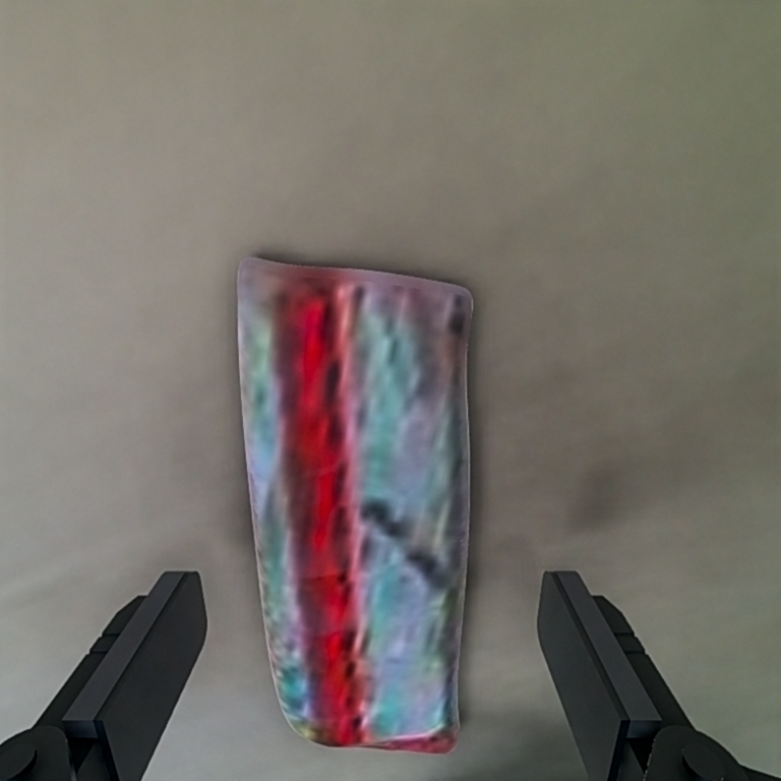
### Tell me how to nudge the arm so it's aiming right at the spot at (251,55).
left 2.4 centimeters / up 12.0 centimeters

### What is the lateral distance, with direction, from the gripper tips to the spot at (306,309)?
left 1.4 centimeters

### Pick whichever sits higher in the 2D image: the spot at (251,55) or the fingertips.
the spot at (251,55)

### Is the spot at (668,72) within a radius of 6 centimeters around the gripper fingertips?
no

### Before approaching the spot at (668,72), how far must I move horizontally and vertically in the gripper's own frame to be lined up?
right 6.2 centimeters / up 11.7 centimeters

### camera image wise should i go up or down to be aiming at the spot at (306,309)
up

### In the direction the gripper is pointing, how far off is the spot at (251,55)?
1.4 centimeters

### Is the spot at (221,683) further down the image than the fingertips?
yes

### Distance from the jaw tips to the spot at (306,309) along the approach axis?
0.5 centimeters

